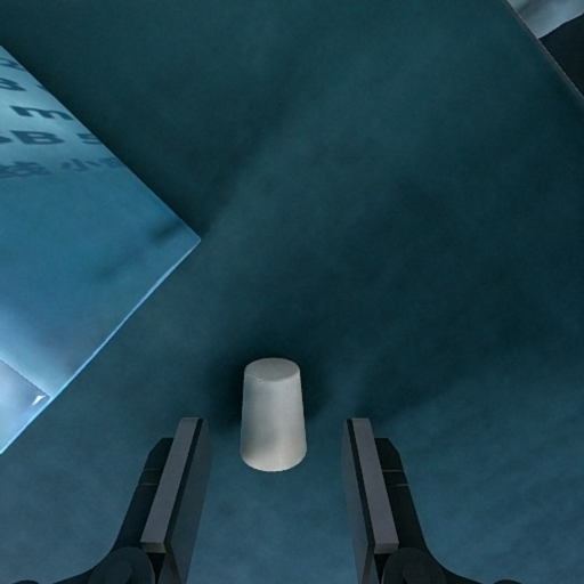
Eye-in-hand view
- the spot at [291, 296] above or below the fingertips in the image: above
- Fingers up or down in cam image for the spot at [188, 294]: up
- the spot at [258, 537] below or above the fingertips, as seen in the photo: below
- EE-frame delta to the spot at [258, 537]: left: 0 inches, down: 2 inches and forward: 0 inches
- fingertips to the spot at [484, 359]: 3 inches
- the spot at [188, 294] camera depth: 5 inches
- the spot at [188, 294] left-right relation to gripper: left
